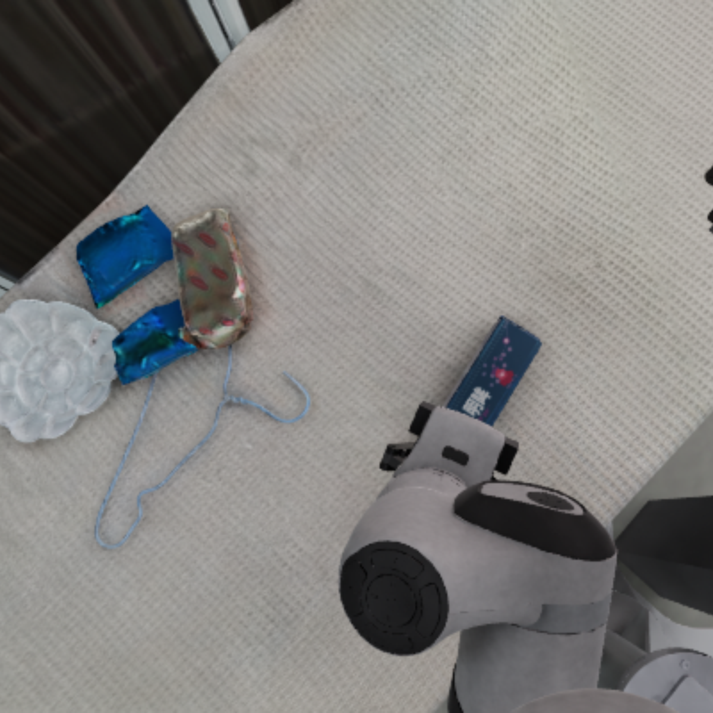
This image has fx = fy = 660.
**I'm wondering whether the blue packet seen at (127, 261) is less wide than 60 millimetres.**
no

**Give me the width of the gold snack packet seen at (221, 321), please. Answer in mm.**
79 millimetres

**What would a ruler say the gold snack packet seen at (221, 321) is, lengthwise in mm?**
169 millimetres

